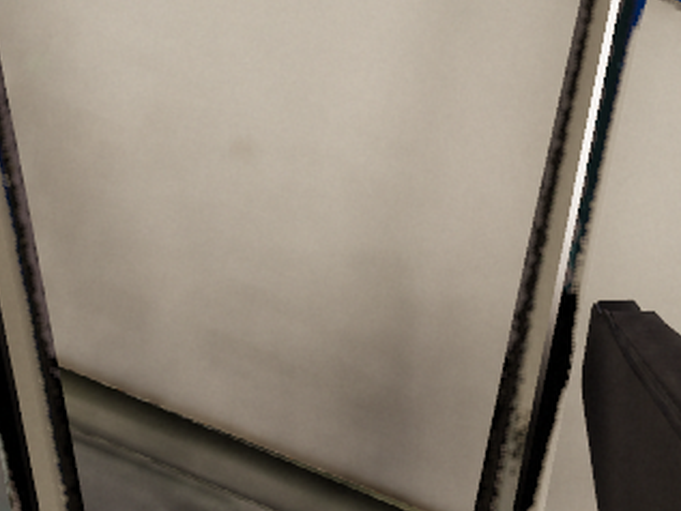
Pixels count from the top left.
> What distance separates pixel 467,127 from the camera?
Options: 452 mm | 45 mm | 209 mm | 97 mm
209 mm
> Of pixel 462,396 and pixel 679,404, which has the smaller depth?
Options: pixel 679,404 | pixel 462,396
pixel 679,404
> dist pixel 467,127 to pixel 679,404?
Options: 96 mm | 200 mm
96 mm
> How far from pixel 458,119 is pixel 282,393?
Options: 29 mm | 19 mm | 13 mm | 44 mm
44 mm
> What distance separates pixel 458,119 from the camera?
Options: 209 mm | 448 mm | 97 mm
209 mm
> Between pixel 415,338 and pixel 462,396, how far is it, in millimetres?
10 mm
